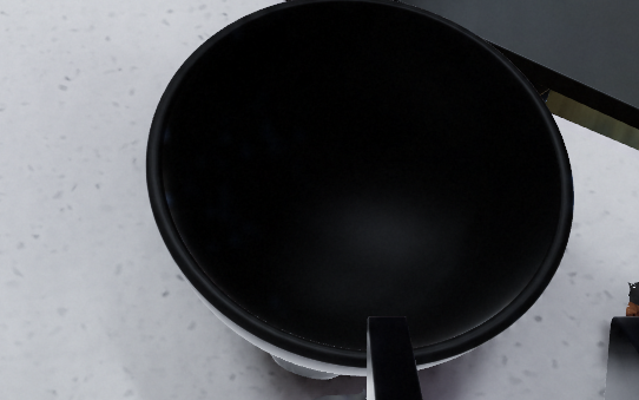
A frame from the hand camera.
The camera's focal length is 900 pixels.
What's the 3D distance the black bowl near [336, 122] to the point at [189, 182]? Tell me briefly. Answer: About 61 mm, straight-line.
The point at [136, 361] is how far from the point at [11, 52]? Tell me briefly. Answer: Estimated: 130 mm.
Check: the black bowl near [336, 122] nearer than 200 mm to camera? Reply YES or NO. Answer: NO
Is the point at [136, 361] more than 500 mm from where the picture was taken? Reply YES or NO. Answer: NO
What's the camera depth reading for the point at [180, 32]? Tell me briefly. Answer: It's 348 mm away.
